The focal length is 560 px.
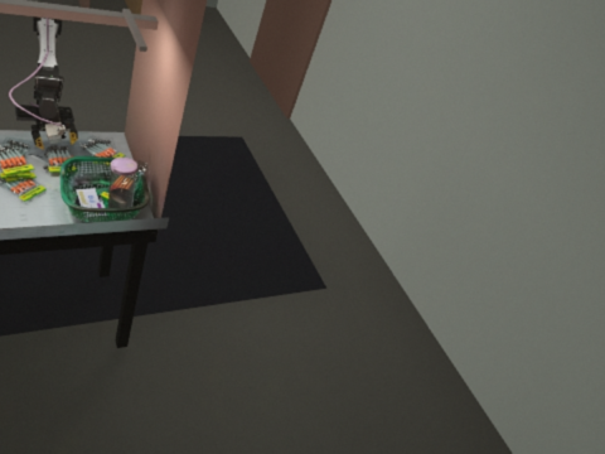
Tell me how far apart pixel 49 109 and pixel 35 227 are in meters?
0.412

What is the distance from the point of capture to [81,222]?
1.919 m

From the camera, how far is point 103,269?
266.2cm

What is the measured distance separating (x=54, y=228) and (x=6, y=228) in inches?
5.41

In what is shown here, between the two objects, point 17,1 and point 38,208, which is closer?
point 17,1

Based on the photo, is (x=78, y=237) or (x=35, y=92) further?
(x=35, y=92)

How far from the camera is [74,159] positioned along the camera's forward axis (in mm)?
1995

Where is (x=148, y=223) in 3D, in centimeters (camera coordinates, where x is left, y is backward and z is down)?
(54.8, -196.3, -1.1)

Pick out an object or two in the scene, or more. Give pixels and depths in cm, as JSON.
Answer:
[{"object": "bagged jig pack", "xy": [18, 188], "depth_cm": 191.5}, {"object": "clear jar", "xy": [119, 193], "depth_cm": 192.7}, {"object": "green plastic basket", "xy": [69, 189], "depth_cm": 200.6}]

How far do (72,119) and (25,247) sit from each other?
2.263ft

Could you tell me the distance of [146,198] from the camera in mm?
1966

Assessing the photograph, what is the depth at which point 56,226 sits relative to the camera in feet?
5.912

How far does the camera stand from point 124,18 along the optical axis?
5.277 feet

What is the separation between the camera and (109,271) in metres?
2.688

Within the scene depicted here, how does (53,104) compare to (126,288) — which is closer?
(53,104)

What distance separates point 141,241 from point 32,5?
2.747ft

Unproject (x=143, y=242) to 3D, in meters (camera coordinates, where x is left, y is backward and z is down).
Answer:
(0.581, -2.018, 0.057)

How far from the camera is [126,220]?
196.6 centimetres
